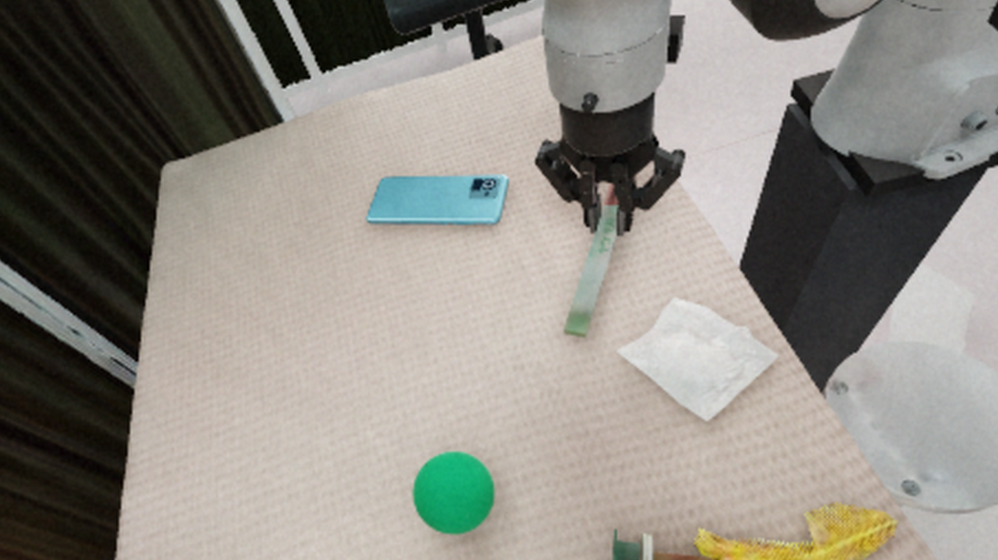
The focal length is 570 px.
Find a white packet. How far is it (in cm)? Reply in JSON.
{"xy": [706, 342], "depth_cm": 49.9}
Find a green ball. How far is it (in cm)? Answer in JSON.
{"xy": [461, 490], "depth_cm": 42.4}
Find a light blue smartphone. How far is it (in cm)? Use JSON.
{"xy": [459, 199], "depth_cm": 65.8}
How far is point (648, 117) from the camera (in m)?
0.45
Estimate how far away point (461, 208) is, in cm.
65.0
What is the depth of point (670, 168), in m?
0.48
